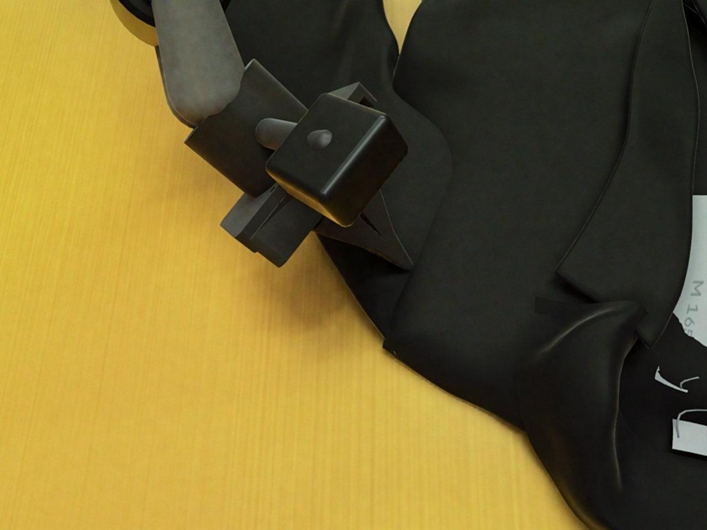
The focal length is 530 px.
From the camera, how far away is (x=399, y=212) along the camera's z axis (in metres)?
0.338

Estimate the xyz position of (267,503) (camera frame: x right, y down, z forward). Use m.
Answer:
(-0.054, 0.148, 0.328)

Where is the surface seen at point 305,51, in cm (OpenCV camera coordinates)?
(-3.7, -16.5, 40.8)

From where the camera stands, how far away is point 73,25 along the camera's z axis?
0.529m

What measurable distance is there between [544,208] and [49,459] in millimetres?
387

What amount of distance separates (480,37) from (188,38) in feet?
0.652

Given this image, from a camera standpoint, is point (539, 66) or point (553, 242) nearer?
point (553, 242)

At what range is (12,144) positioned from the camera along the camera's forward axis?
503 mm

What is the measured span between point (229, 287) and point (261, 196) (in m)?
0.128

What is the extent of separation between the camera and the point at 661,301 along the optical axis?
0.260 m

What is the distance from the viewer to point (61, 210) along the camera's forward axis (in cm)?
45.8

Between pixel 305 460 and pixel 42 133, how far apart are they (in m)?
0.396

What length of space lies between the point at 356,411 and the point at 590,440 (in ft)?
0.449

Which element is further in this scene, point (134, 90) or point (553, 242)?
point (134, 90)

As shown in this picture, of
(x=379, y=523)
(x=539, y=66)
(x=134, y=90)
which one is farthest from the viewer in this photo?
(x=134, y=90)

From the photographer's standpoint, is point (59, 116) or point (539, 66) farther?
point (59, 116)

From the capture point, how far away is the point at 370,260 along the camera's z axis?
1.095 feet

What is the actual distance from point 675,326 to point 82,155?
0.472 meters

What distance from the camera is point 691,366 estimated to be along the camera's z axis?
26.8 cm

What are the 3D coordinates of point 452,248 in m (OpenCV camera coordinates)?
(0.061, -0.010, 0.324)

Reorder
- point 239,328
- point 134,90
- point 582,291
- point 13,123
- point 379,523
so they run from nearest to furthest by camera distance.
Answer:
point 582,291, point 379,523, point 239,328, point 134,90, point 13,123

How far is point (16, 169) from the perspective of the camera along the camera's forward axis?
49.1 centimetres

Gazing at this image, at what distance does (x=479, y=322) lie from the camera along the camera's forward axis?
0.305 meters
